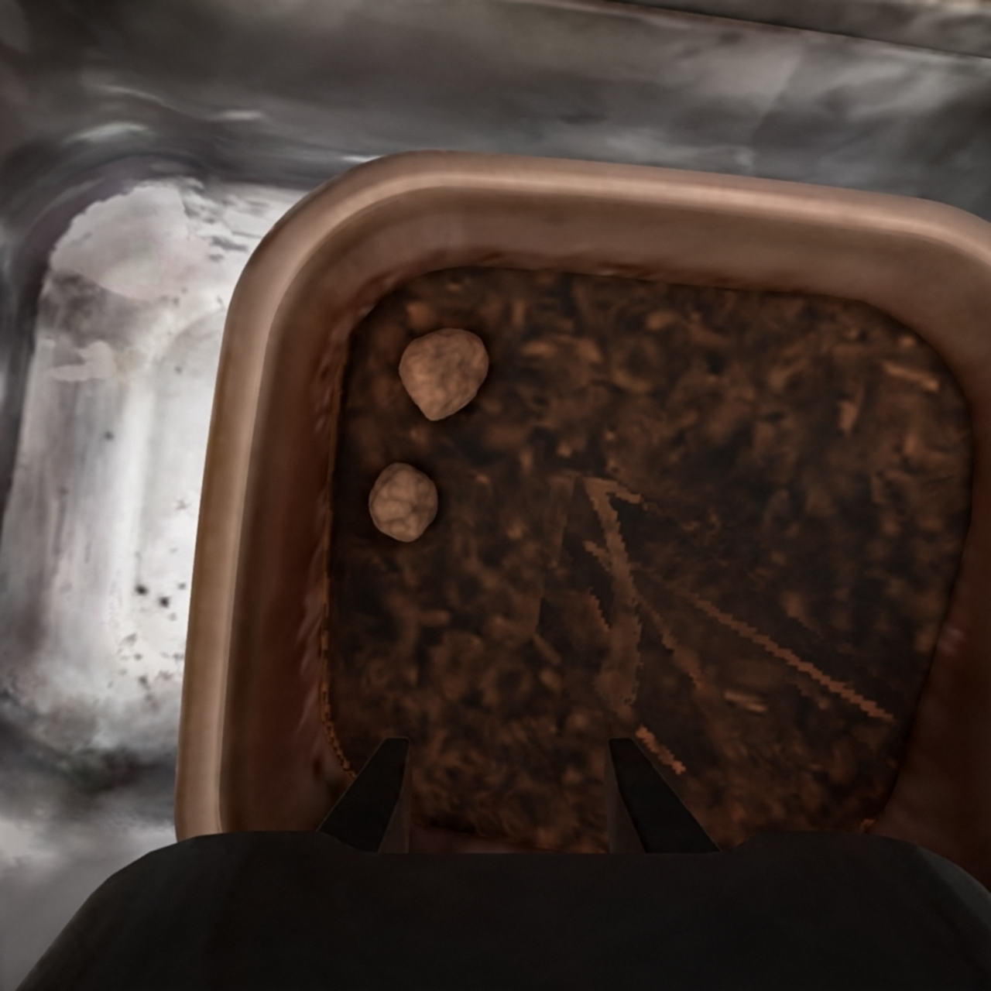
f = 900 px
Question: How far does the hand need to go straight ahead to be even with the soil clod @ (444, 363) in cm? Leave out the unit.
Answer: 11.4

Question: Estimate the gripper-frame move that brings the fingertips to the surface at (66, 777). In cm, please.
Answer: left 17.9, down 16.4, forward 16.0

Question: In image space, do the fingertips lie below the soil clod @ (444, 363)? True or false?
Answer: True

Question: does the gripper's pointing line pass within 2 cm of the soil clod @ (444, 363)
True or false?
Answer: False

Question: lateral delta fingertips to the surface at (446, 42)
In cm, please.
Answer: left 1.6

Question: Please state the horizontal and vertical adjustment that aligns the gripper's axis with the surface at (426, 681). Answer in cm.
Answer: left 2.3, down 6.8

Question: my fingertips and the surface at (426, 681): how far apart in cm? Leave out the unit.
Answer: 12.7

